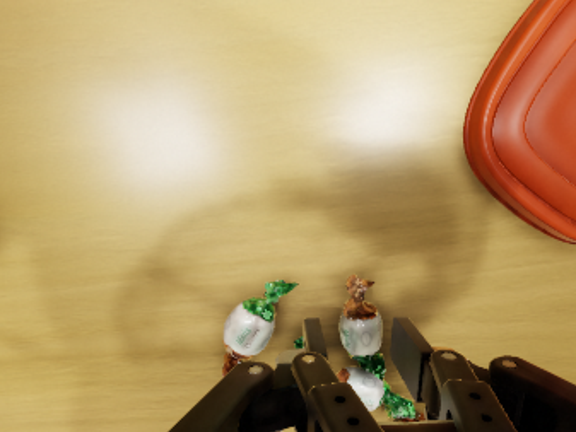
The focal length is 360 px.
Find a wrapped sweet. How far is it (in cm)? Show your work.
Location: (356, 332)
Endpoints: (338, 328), (382, 326)
Apparent size = sqrt((382 - 338)**2 + (328 - 326)**2) = 44 px
Physical size ~ 2.2 cm
Depth = focal length * physical size / apparent size = 360 * 2.2 / 44 = 18.0 cm
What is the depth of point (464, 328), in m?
0.20
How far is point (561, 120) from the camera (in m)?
0.17
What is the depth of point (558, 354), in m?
0.21
